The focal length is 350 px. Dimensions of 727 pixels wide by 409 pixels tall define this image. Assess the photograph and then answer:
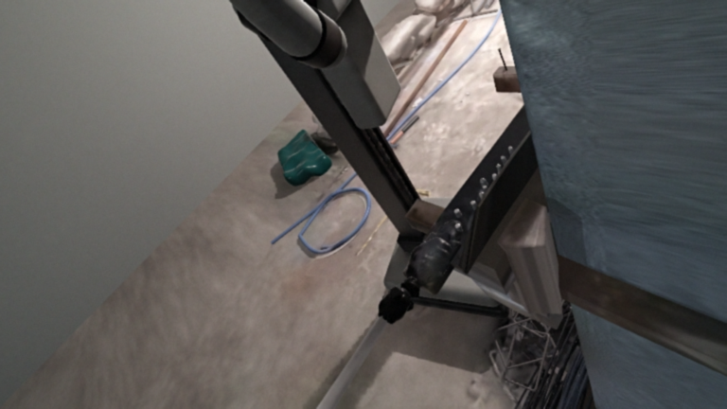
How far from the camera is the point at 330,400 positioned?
13.74 inches

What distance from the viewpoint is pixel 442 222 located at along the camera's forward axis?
0.430 meters

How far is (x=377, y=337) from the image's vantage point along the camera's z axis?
0.364 metres

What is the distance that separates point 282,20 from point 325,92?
435 millimetres

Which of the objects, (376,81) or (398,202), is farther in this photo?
(398,202)

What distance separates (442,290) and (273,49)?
965 mm

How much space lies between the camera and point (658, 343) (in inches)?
15.51

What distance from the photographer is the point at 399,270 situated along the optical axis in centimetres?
141.2

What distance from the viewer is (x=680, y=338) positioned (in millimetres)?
368

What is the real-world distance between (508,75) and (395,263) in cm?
91.0

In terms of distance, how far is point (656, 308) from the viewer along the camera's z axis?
39.1 centimetres

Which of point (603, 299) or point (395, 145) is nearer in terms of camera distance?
point (603, 299)

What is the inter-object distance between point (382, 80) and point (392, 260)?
2.643 feet

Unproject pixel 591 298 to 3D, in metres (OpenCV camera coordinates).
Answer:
(0.278, 0.115, 0.422)

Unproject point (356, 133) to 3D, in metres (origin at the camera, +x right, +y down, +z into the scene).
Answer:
(-0.021, -0.206, 1.010)

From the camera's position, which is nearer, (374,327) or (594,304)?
(374,327)

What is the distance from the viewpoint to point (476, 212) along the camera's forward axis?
1.195 feet
